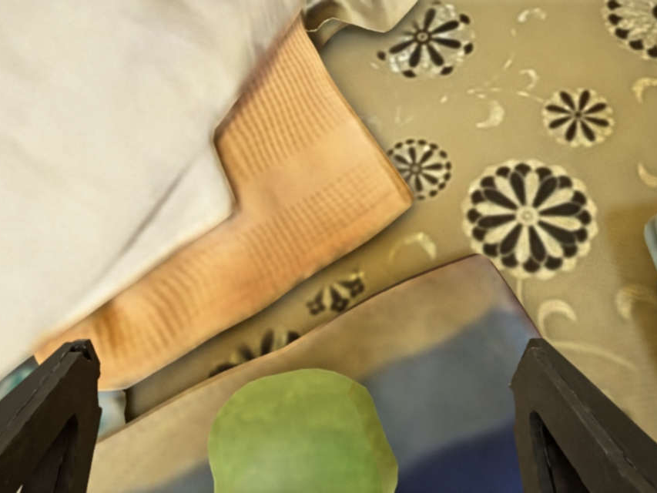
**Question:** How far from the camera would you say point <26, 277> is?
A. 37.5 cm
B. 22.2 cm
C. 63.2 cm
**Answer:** B

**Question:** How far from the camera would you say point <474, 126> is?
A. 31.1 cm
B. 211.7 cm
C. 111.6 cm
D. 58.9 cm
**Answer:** A

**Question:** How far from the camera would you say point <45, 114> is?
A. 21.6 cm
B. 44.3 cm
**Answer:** A

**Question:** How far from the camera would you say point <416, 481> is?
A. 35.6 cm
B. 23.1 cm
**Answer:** B

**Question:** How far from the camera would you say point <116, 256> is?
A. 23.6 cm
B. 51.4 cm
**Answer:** A

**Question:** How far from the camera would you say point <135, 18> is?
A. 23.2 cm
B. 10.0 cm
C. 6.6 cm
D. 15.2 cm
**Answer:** A

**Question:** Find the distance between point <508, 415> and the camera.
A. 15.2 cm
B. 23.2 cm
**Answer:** B

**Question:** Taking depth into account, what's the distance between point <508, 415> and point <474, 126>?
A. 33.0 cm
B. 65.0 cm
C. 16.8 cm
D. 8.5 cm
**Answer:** C

